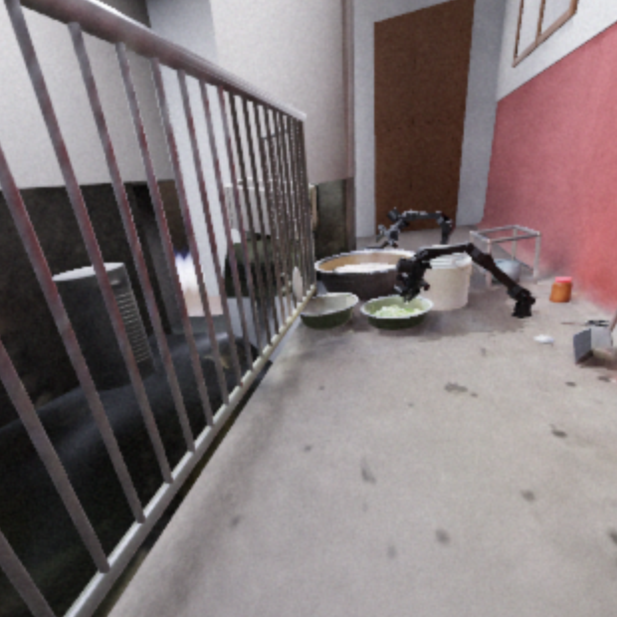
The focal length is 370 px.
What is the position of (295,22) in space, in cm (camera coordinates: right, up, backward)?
(-11.4, 164.0, -257.1)

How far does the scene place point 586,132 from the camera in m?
2.161

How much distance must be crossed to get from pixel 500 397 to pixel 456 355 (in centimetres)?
32.8

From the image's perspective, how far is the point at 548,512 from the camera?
780 millimetres

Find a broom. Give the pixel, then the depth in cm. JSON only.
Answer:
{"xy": [600, 339], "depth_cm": 137.8}

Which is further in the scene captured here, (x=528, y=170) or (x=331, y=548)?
(x=528, y=170)

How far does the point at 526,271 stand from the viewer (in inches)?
99.54

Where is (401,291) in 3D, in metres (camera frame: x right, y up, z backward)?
(0.404, 0.016, -1.757)

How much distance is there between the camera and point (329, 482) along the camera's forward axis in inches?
36.04

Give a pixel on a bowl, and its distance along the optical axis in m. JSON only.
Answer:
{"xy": [385, 319], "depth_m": 1.796}

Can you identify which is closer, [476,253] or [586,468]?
[586,468]

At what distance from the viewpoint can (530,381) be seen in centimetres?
129.3

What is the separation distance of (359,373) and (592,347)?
79.2 centimetres

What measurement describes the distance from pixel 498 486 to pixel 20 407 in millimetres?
985

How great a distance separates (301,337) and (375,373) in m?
0.555

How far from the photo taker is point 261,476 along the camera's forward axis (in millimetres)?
957

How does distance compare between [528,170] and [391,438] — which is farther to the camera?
[528,170]

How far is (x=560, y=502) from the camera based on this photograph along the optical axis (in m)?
0.803

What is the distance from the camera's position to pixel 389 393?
1.311 meters
